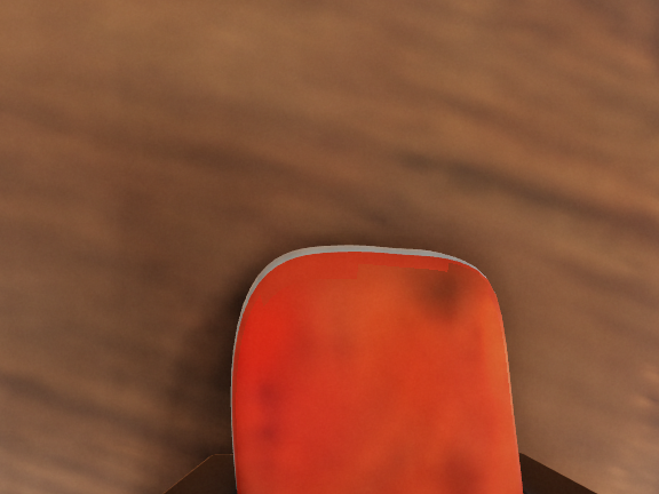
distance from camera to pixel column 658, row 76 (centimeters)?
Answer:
11.1 cm
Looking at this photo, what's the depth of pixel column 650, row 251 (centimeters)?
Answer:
11.5 cm
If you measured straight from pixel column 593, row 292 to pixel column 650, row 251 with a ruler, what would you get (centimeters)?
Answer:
0.9 cm
